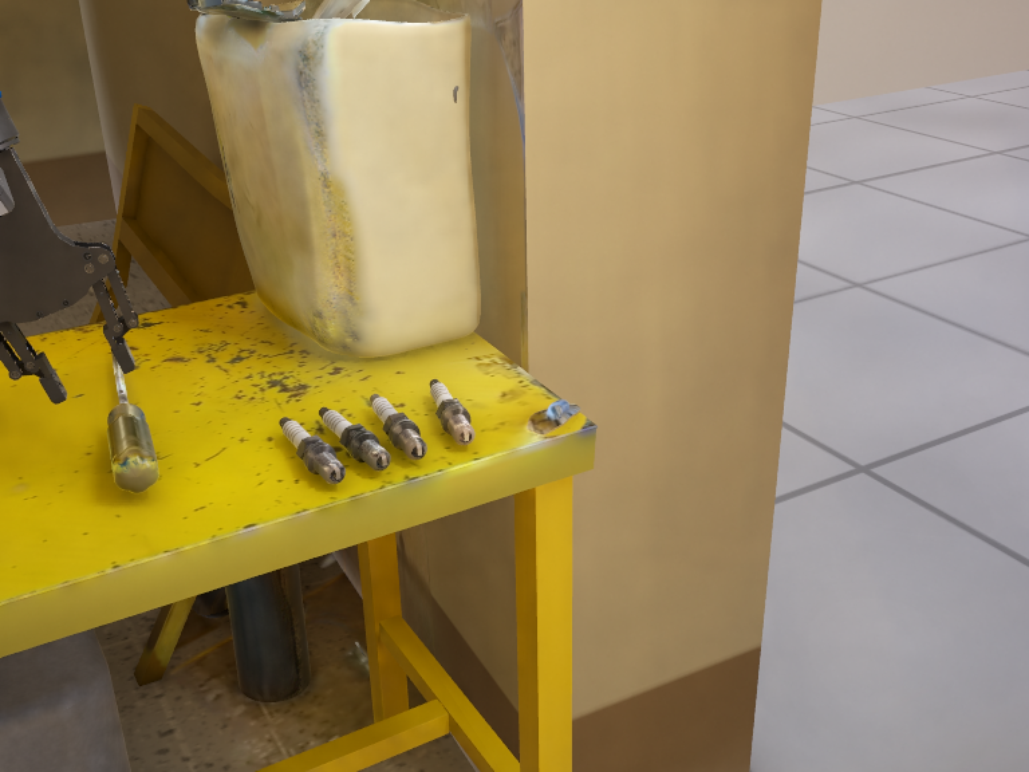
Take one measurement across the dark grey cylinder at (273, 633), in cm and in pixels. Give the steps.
True size ≈ 8.5 cm
Edge pixels: (233, 640), (305, 629)
Apparent size = sqrt((305 - 233)^2 + (640 - 629)^2) = 73 px
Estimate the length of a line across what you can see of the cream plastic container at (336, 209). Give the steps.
True size ≈ 24.6 cm
Edge pixels: (333, 18), (345, 355)
Apparent size = sqrt((345 - 333)^2 + (355 - 18)^2) = 337 px
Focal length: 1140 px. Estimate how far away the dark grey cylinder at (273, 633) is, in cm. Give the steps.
Depth = focal length * true size / apparent size = 1140 * 8.5 / 73 = 132.7 cm
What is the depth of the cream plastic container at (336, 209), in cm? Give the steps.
Depth = focal length * true size / apparent size = 1140 * 24.6 / 337 = 83.2 cm
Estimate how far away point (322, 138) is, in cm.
79.4
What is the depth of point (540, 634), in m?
0.844
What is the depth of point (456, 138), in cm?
84.3
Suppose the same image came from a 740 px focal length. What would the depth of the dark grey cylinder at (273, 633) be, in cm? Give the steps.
Depth = focal length * true size / apparent size = 740 * 8.5 / 73 = 86.2 cm
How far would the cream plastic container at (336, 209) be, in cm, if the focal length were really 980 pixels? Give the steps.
Depth = focal length * true size / apparent size = 980 * 24.6 / 337 = 71.5 cm
